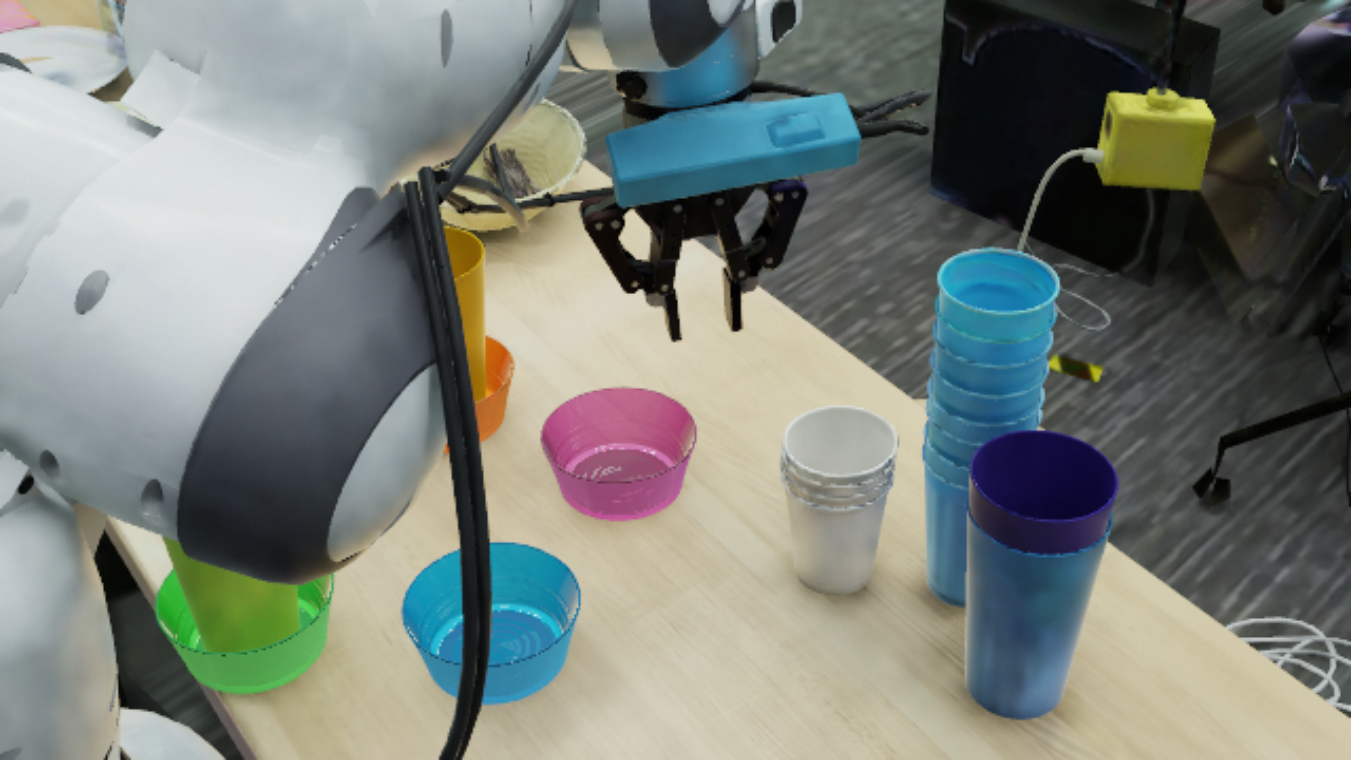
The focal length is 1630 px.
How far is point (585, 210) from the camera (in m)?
0.97
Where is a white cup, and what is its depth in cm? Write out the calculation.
Pixel: (834, 448)
Opposite edges: (783, 445), (898, 445)
Span in the image = 898 - 783 = 115 px
Physical span ~ 7.9 cm
Depth = focal length * physical span / span in the image = 1630 * 7.9 / 115 = 112.0 cm
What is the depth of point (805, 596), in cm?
116.0
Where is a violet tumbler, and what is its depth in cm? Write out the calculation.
Pixel: (1073, 507)
Opposite edges: (969, 492), (1116, 492)
Span in the image = 1116 - 969 = 147 px
Physical span ~ 9.0 cm
Depth = focal length * physical span / span in the image = 1630 * 9.0 / 147 = 99.8 cm
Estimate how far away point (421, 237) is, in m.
0.46
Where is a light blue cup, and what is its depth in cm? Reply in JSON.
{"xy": [988, 431], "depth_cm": 104.2}
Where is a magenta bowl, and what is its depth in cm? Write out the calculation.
Pixel: (615, 450)
Opposite edges: (544, 453), (691, 453)
Span in the image = 691 - 544 = 147 px
Physical span ~ 11.2 cm
Depth = focal length * physical span / span in the image = 1630 * 11.2 / 147 = 124.2 cm
